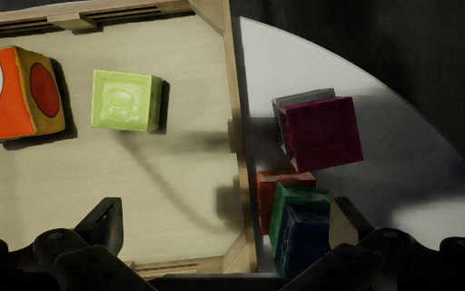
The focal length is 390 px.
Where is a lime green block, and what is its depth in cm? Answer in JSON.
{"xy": [113, 100], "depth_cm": 36.5}
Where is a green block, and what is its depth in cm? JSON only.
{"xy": [314, 197], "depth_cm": 34.8}
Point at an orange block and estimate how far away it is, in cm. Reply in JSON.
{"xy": [266, 187], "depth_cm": 37.8}
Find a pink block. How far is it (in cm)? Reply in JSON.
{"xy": [326, 126], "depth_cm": 31.6}
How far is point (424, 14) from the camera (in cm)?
111.3
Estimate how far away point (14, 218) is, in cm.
43.1
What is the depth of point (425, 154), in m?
0.423
